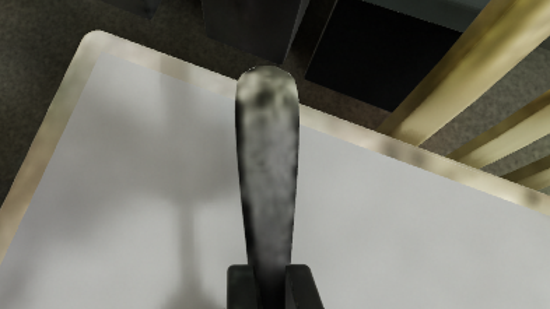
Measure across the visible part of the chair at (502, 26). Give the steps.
Physical size ≈ 3.5 cm
Endpoints: (485, 7), (528, 54)
Apparent size = √((528 − 485)² + (54 − 7)²) = 64 px
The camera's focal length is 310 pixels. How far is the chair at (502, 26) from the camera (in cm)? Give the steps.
Depth = focal length × physical size / apparent size = 310 × 3.5 / 64 = 17.0 cm
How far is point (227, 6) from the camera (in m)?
0.787
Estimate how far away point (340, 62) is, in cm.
80.0
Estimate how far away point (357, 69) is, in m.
0.800
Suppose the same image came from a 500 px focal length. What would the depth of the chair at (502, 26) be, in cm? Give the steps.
Depth = focal length × physical size / apparent size = 500 × 3.5 / 64 = 27.3 cm
